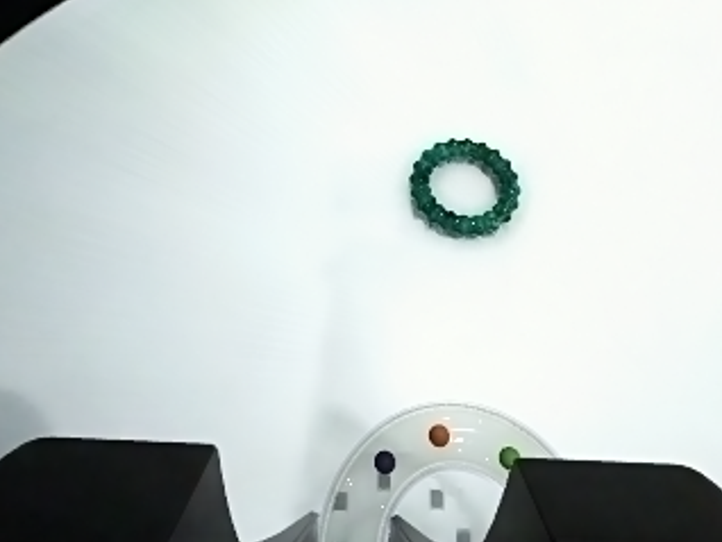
Prompt: How far does the camera sit from the point at 271,427?
A. 1041 millimetres
B. 488 millimetres
C. 228 millimetres
Response: C

Prompt: What's the camera depth reading for the point at 403,178?
A. 401 millimetres
B. 578 millimetres
C. 278 millimetres
Response: C

Prompt: Let me check the distance from the dark green ring seen at 430,162 to the point at 403,178.
A. 31 millimetres
B. 51 millimetres
C. 19 millimetres
Response: C

Prompt: Work out which of the point at 116,69 and the point at 103,236 is closer to the camera.
A. the point at 116,69
B. the point at 103,236
Response: B

Prompt: Checking: how far is the dark green ring seen at 430,162 from my camera right now?
A. 150 millimetres
B. 270 millimetres
C. 46 millimetres
D. 83 millimetres
Response: B

